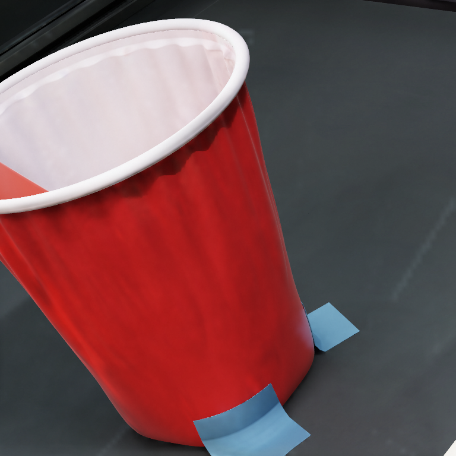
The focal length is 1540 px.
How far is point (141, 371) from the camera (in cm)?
46.6
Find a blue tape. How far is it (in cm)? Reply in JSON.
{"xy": [221, 431], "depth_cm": 48.1}
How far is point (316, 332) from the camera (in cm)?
52.2
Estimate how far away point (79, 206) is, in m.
0.424
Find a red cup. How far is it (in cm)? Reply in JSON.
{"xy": [183, 259], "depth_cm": 44.3}
